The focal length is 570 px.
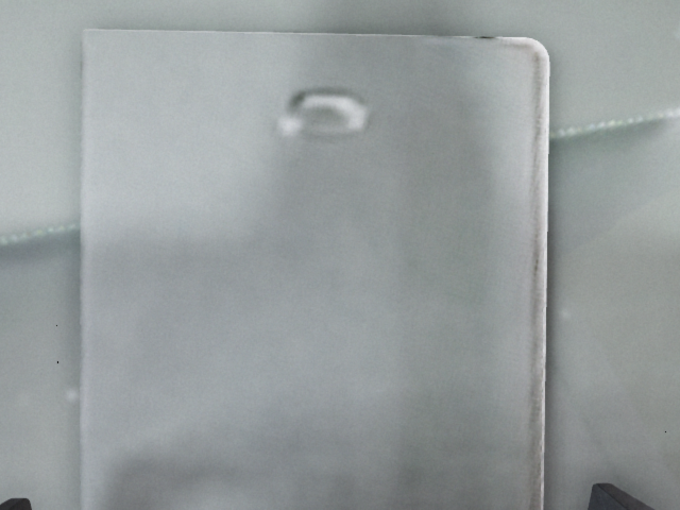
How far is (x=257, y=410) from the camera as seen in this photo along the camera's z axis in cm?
11.5

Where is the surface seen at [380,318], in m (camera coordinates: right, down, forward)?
(0.008, 0.013, 0.115)

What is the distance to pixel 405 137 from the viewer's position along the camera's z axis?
115 millimetres

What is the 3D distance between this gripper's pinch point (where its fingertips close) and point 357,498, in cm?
1.4

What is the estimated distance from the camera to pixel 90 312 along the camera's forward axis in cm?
11.4

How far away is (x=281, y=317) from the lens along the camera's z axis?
0.115 m

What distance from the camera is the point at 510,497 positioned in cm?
11.6

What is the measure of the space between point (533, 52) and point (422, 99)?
25 mm

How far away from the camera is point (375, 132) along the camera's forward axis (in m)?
0.115

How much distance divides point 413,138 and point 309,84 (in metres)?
0.023

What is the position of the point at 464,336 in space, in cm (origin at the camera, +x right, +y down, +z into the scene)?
(2.5, 1.6, 11.6)

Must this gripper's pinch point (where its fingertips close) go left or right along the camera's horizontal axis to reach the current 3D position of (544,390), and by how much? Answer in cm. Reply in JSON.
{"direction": "right", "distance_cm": 4.6}

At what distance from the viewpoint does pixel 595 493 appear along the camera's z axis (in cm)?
10.2

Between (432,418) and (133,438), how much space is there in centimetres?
6.0

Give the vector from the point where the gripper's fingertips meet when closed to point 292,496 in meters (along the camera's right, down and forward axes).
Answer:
(-0.006, 0.001, 0.011)

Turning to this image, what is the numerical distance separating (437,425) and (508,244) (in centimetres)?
3.9

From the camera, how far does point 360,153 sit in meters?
0.115

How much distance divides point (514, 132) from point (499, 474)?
70mm

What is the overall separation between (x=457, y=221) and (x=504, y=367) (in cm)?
3.1

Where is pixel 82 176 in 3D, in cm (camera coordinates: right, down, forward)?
(-5.1, -1.5, 11.4)

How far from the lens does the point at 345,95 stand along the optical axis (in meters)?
0.115
